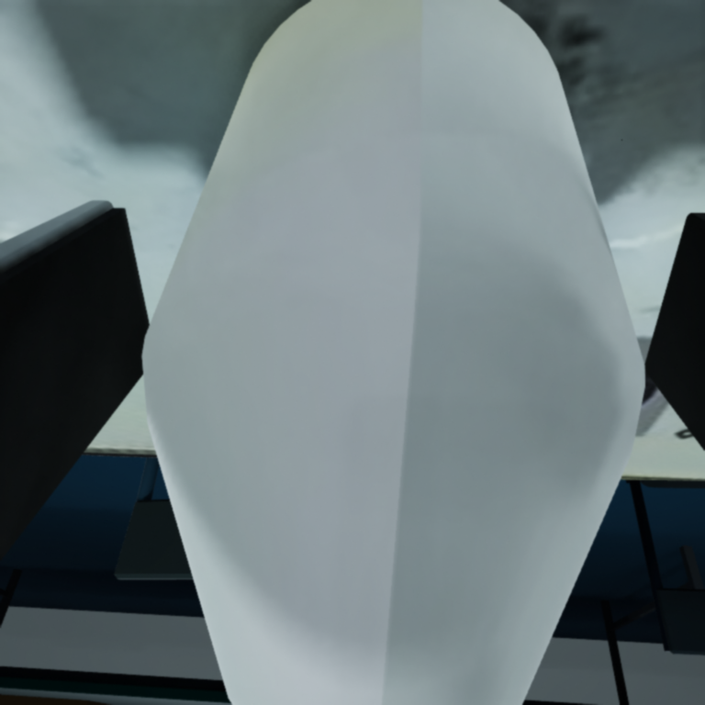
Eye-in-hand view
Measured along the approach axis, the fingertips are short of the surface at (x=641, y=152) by 6 cm.
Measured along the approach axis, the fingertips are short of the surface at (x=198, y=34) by 4 cm.
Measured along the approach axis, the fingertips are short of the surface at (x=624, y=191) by 6 cm.
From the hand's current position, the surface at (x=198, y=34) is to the left.
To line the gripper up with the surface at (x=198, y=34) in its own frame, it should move 4 cm left and 4 cm up.
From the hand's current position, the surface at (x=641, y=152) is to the right.
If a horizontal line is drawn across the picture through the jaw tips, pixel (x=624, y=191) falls above it.
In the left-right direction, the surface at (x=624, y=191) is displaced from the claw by 6 cm right.
